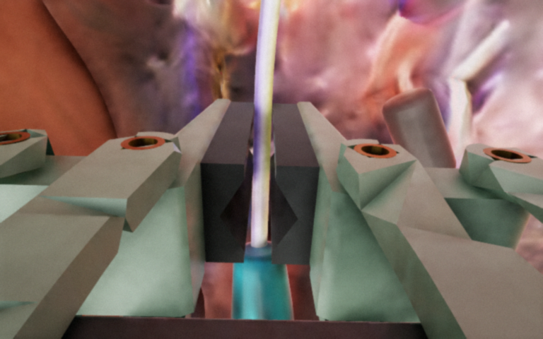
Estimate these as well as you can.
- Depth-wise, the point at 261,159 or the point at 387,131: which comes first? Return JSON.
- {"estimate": "point at 261,159"}
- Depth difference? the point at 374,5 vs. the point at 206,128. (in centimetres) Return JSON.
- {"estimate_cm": 4.1}
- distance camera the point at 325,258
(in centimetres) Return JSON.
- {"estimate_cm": 4.9}
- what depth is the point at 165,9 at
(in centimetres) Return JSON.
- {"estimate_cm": 13.1}
